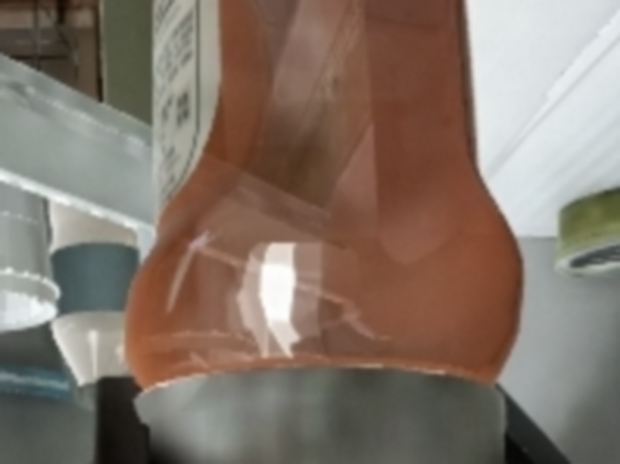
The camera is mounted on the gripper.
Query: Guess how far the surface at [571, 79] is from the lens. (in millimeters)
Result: Somewhere near 680 mm.
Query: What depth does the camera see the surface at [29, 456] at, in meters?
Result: It's about 0.608 m away.
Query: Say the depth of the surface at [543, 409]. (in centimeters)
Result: Estimated at 92.9 cm.
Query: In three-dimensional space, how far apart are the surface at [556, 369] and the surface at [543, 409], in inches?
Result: approx 1.5 in
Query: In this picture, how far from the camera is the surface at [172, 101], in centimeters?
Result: The surface at [172, 101] sits about 15.1 cm away.
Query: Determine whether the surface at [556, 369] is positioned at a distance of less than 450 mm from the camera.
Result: No
